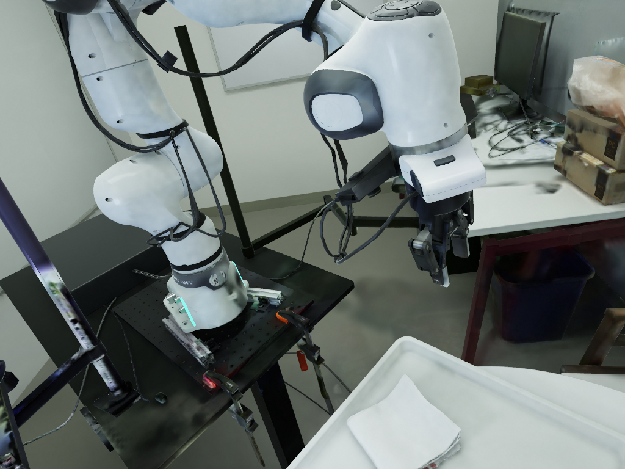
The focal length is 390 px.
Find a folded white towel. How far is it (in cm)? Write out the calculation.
Pixel: (388, 429)
Endpoints: (371, 459), (436, 408)
Apparent size = sqrt((436 - 371)**2 + (459 - 408)**2) = 83 px
Physical size ~ 15.0 cm
Depth = focal length * physical size / apparent size = 390 * 15.0 / 83 = 70.5 cm
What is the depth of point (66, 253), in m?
1.193
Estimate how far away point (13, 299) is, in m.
1.188
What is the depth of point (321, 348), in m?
1.929
